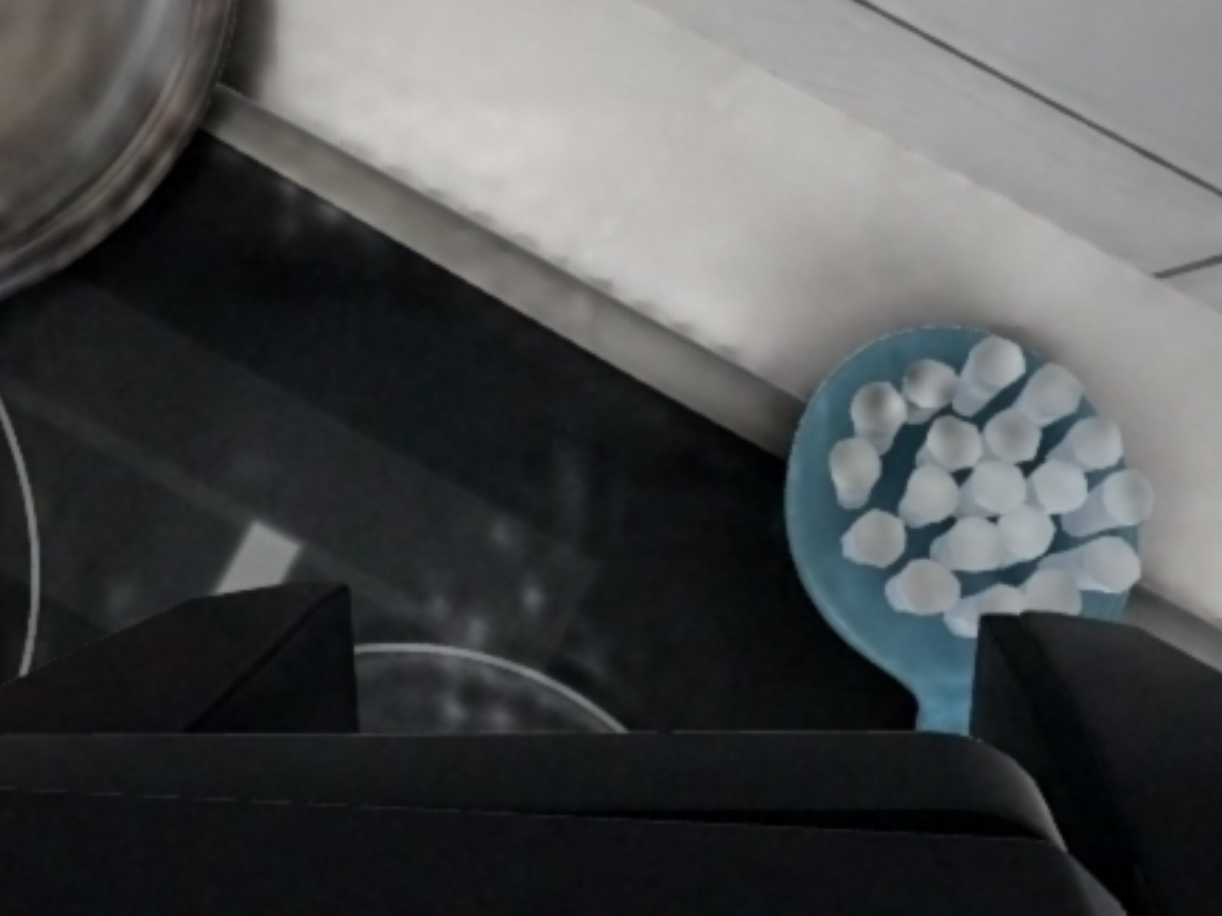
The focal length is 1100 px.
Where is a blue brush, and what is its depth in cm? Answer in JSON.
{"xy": [934, 512], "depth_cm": 11.5}
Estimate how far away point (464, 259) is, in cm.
14.0
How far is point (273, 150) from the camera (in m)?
0.14
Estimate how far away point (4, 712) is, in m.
0.07
